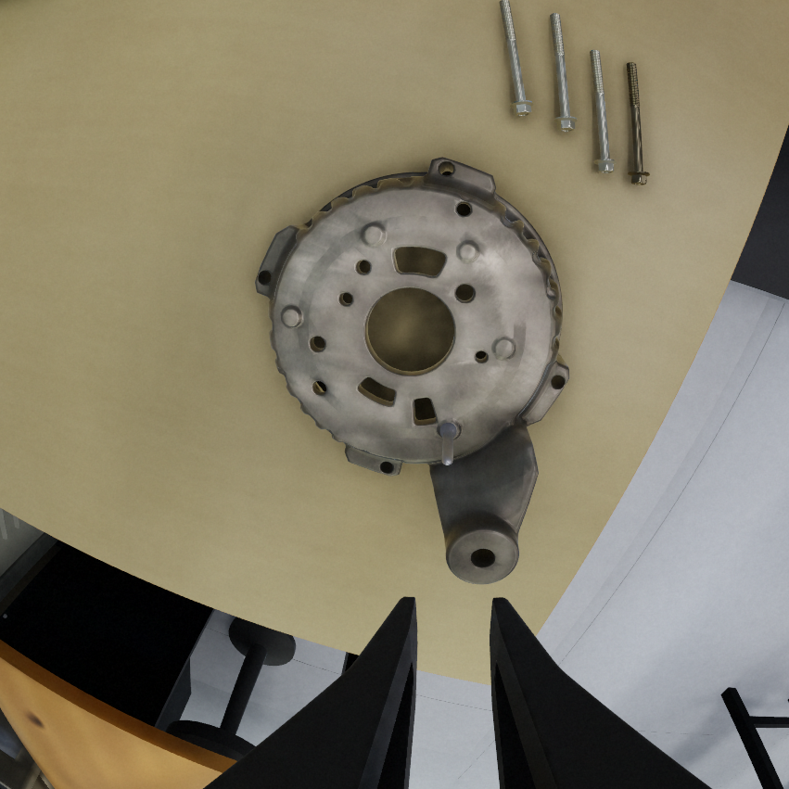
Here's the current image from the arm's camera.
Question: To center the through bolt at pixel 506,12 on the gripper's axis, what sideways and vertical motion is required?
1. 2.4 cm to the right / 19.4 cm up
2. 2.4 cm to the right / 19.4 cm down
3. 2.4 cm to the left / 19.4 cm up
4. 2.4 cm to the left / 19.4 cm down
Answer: 1. 2.4 cm to the right / 19.4 cm up

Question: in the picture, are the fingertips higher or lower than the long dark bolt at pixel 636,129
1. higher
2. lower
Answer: 2. lower

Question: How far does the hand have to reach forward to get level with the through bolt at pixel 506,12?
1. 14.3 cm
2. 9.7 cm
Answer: 1. 14.3 cm

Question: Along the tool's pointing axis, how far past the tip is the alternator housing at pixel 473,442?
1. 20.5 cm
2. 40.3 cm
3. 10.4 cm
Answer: 3. 10.4 cm

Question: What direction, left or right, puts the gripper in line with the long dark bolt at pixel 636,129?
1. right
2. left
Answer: 1. right

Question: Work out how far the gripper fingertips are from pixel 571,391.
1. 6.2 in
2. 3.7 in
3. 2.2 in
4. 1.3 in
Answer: 1. 6.2 in

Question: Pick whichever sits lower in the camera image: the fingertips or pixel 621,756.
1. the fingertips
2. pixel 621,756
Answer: 2. pixel 621,756

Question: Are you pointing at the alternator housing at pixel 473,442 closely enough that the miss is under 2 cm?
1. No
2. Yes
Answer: 2. Yes

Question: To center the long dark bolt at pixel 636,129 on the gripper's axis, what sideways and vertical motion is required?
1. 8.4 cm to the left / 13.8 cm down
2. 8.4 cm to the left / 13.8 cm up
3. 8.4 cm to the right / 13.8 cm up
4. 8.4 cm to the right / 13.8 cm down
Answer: 3. 8.4 cm to the right / 13.8 cm up

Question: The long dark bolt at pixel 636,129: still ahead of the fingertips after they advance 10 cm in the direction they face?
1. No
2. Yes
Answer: 2. Yes

